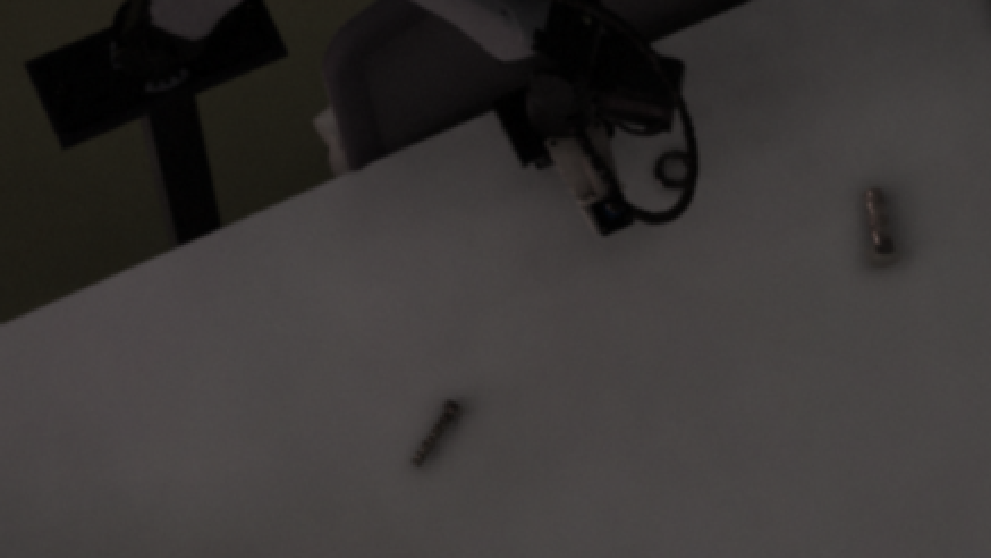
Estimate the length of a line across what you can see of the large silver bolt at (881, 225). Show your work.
True size ~ 6.9 cm
Opposite edges: (879, 188), (885, 267)
Apparent size = sqrt((885 - 879)**2 + (267 - 188)**2) = 79 px
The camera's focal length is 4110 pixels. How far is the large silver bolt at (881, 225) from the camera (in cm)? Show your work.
Distance from the camera = focal length * true size / apparent size = 4110 * 6.9 / 79 = 359.0 cm
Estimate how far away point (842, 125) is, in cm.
356.4
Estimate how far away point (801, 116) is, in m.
3.565
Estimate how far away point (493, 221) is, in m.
3.519
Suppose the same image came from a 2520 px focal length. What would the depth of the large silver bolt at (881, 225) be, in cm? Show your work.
Distance from the camera = focal length * true size / apparent size = 2520 * 6.9 / 79 = 220.1 cm
